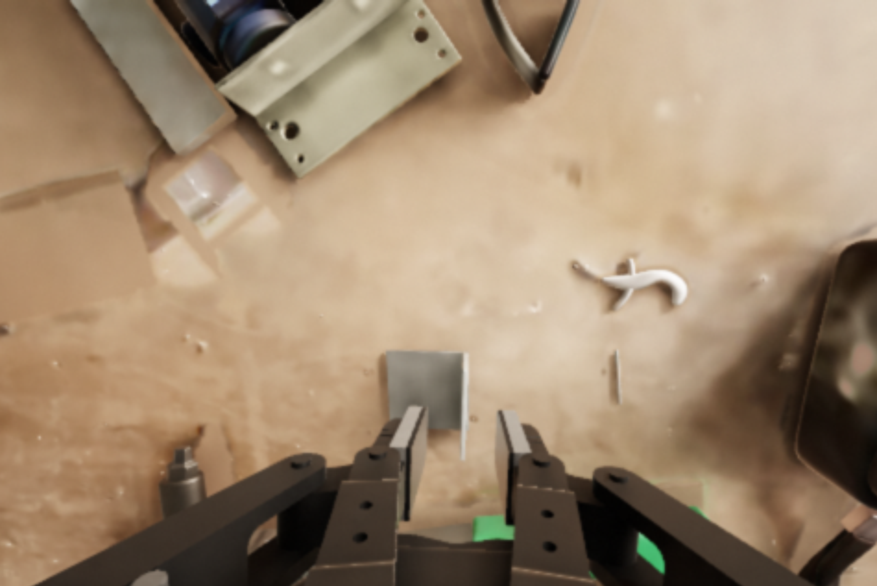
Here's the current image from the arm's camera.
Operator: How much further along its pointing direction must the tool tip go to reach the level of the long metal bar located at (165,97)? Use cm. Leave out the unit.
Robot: 4.6
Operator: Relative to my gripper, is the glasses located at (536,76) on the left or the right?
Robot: right
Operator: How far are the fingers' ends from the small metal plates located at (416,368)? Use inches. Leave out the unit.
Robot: 2.2
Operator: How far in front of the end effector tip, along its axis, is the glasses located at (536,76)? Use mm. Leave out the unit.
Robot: 17
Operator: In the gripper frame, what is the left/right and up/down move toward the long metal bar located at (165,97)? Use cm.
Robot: left: 13.8, then up: 14.2
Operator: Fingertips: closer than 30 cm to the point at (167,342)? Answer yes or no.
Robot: yes
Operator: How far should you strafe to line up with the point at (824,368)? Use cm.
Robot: right: 16.6
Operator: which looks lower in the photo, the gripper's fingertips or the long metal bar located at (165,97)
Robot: the gripper's fingertips
